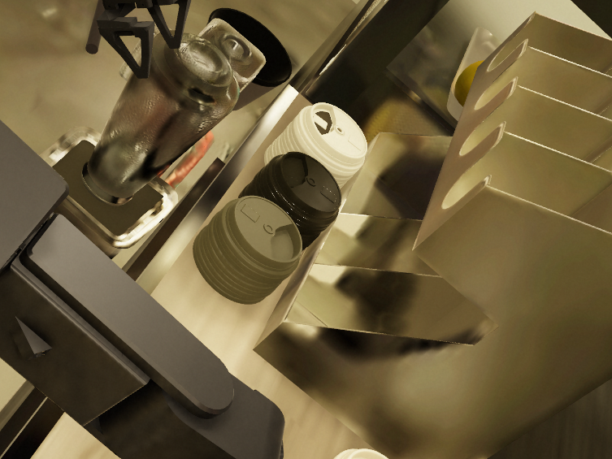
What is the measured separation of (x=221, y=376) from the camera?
1.948 feet

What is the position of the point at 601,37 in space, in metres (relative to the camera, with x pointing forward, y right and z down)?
(1.120, 0.327, -0.213)

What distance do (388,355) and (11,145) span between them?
0.482 m

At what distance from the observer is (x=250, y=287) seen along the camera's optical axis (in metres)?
0.967

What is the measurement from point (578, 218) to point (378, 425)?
10.70 inches

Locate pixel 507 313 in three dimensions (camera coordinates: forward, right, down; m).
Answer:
(0.853, 0.171, 0.071)

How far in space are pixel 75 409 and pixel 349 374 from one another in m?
0.399

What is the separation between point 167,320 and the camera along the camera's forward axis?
584mm

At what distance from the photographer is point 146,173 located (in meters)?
1.835

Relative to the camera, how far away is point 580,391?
873mm

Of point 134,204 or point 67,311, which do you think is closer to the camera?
point 67,311

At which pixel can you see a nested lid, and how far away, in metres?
[256, 215], 0.976 metres

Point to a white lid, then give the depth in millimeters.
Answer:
(349, 145), 1131 millimeters

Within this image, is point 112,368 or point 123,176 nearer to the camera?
point 112,368

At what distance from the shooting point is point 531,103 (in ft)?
3.170

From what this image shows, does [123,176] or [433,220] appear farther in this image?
[123,176]

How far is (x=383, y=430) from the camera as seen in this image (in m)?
0.962

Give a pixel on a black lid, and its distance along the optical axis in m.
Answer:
[306, 206], 1.031 m

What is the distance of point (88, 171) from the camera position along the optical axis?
6.156 ft

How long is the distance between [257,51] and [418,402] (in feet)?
3.919
